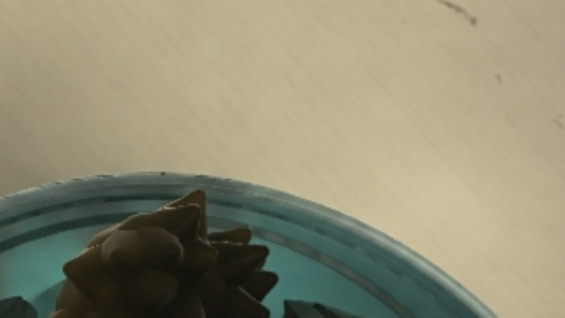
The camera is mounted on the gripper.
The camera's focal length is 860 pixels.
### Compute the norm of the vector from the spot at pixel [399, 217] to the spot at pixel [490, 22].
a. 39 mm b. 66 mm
b.

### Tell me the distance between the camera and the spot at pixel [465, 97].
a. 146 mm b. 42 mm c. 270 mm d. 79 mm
c.

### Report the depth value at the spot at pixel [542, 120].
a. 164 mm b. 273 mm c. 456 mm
b.

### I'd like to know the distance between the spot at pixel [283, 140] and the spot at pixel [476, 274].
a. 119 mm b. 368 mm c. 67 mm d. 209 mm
c.

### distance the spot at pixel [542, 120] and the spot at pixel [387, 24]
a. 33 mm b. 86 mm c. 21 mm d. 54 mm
d.

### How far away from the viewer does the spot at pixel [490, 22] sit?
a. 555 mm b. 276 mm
b.

